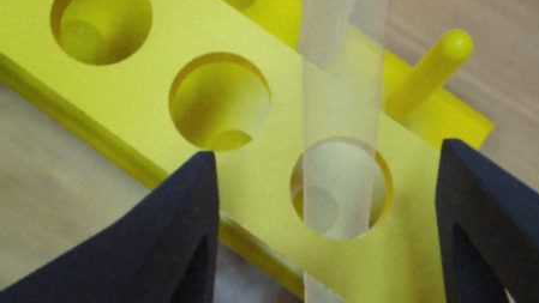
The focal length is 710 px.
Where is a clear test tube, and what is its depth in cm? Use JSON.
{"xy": [341, 68], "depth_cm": 12.2}
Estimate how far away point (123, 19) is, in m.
0.240
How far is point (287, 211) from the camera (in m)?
0.150
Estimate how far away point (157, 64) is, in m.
0.155
